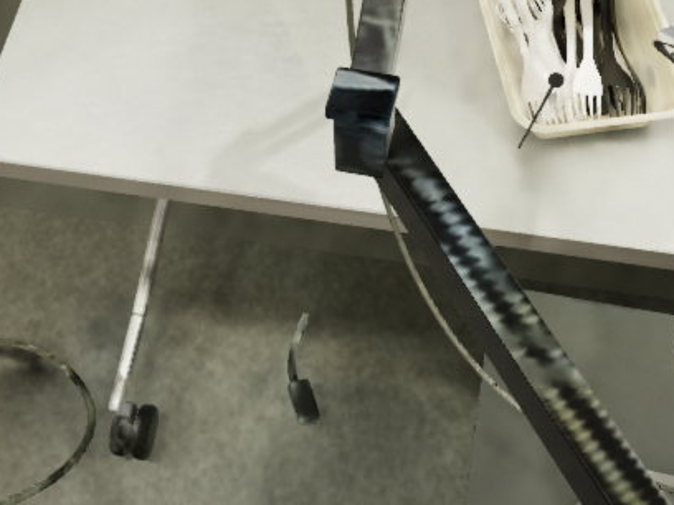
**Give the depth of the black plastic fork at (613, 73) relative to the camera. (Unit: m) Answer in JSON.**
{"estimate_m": 1.087}

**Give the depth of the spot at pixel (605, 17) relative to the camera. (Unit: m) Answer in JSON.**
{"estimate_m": 1.124}

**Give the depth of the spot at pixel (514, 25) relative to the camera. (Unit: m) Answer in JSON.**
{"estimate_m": 1.106}

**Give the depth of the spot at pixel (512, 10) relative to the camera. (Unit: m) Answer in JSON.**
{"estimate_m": 1.125}

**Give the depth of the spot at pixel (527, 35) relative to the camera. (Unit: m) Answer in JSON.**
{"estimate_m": 1.107}

